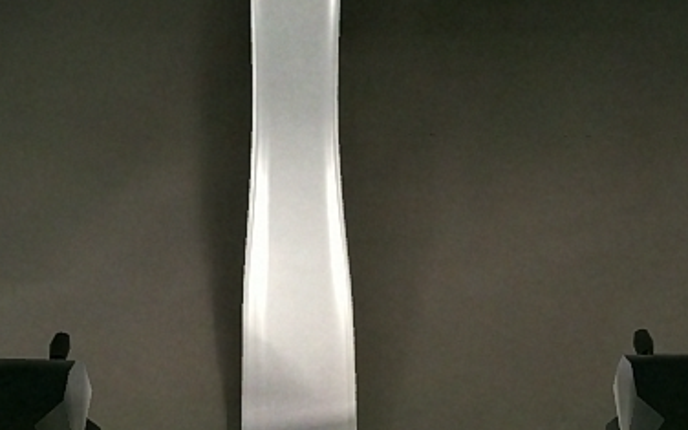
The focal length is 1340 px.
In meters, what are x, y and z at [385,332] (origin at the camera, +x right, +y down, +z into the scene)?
(0.005, 0.014, 0.165)

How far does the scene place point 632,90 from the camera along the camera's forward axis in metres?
0.140

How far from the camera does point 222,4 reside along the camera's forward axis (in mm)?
133

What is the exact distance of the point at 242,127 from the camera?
0.470 feet

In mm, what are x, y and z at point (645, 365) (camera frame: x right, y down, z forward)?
(21, 11, 94)

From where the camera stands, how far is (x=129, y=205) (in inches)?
5.94

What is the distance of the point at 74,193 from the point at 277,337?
0.091 ft

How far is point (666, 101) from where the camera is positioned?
0.141m

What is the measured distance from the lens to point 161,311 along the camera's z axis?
0.533 feet

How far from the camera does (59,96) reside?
0.141 meters

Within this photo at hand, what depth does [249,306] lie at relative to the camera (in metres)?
0.148

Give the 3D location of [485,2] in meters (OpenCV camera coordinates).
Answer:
(0.014, -0.021, 0.133)

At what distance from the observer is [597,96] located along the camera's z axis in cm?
14.0
